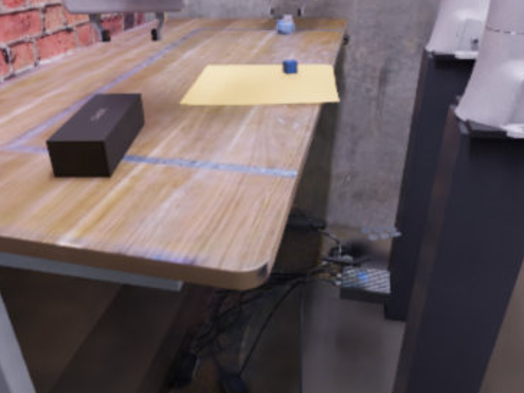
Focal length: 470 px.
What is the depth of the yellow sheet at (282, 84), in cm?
100.3
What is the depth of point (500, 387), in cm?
133.0
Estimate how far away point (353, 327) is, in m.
1.553
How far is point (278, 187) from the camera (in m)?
0.599
